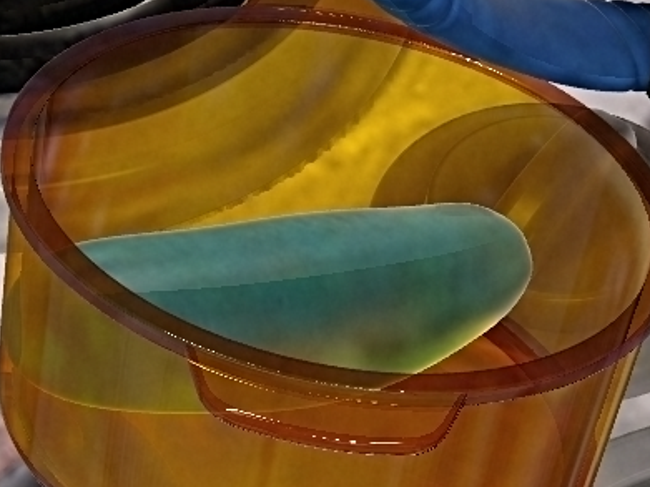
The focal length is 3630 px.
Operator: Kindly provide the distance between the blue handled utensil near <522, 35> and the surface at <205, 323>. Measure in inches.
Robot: 2.4in.
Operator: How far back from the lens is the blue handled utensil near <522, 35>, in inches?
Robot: 18.9in.
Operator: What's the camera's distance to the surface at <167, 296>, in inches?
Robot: 17.9in.
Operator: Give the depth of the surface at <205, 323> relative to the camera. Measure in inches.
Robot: 17.9in.
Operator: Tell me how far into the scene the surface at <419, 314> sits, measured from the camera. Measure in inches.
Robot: 18.4in.
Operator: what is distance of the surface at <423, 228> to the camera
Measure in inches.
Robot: 18.7in.
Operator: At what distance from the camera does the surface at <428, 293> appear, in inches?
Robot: 18.5in.
